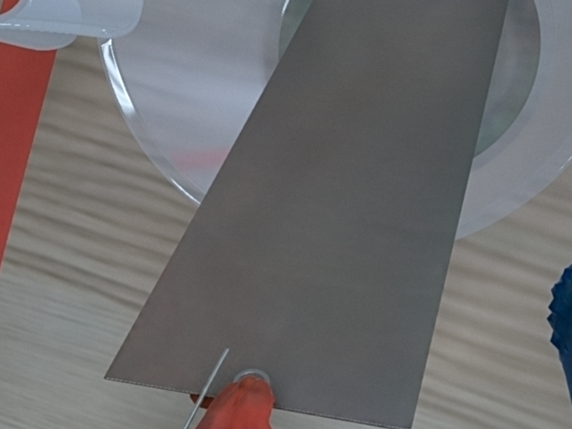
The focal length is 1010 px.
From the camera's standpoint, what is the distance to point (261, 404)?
13.5 cm

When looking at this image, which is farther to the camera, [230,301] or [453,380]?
[453,380]

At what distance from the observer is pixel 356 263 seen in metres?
0.16

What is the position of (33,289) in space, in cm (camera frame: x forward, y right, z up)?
(28.2, -7.1, -2.1)

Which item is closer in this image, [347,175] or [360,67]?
[347,175]

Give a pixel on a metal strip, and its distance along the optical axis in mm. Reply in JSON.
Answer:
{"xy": [356, 250], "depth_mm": 162}

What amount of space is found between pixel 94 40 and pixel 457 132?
0.416 ft

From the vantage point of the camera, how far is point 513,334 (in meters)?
0.25

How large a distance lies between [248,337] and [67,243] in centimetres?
14.3

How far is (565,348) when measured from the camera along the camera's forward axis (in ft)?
0.37

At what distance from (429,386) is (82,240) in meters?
0.10

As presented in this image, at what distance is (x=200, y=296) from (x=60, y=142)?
13.7cm

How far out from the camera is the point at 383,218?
0.552ft

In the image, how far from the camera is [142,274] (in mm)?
275

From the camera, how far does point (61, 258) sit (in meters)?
0.28

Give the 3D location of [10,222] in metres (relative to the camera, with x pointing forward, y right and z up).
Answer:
(0.283, -0.078, -0.002)

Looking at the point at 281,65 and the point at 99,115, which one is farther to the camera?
the point at 99,115

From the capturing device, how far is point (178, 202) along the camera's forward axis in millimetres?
272
